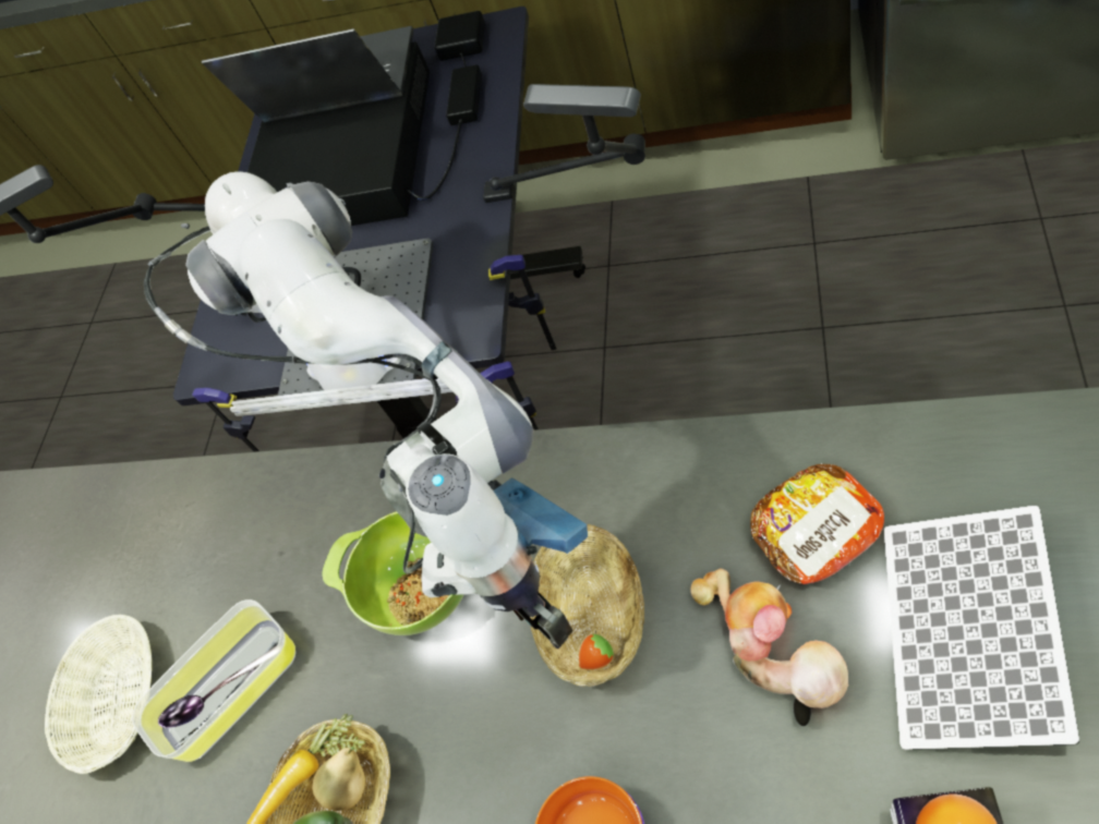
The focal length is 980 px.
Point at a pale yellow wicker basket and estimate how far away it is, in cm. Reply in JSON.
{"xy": [103, 741], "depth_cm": 147.7}
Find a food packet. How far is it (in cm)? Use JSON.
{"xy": [834, 521], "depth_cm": 135.7}
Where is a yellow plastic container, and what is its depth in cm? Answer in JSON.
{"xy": [186, 678], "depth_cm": 147.2}
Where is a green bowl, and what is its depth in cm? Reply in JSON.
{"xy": [365, 602], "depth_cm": 146.4}
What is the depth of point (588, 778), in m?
1.232
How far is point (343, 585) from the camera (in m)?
1.428
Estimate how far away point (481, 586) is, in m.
1.119
